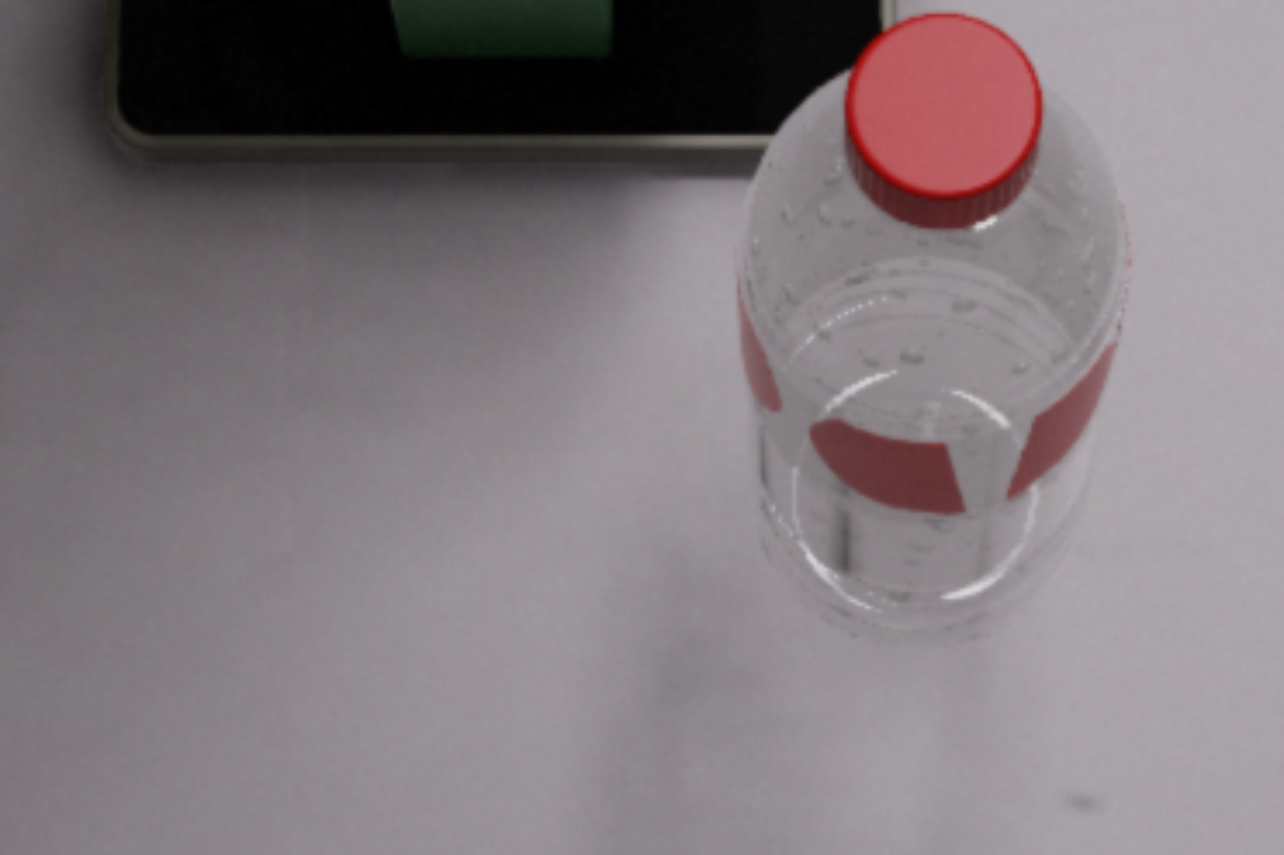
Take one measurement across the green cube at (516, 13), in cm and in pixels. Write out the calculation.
True span ~ 4.0 cm
Edges: (395, 13), (611, 13)
Apparent span = 611 - 395 = 216 px
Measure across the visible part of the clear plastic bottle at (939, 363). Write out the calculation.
True span ~ 6.1 cm
Edges: (740, 349), (1110, 375)
Apparent span = sqrt((1110 - 740)**2 + (375 - 349)**2) = 371 px
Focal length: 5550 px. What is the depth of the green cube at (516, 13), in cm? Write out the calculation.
Depth = focal length * true span / apparent span = 5550 * 4.0 / 216 = 102.8 cm
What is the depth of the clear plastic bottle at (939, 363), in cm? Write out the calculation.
Depth = focal length * true span / apparent span = 5550 * 6.1 / 371 = 91.3 cm
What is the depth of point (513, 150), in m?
1.06
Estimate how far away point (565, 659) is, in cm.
103.9
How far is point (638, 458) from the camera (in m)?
1.05
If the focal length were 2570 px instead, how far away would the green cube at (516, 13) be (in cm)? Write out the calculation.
Depth = focal length * true span / apparent span = 2570 * 4.0 / 216 = 47.6 cm
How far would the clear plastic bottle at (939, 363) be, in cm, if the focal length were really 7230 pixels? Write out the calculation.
Depth = focal length * true span / apparent span = 7230 * 6.1 / 371 = 118.9 cm
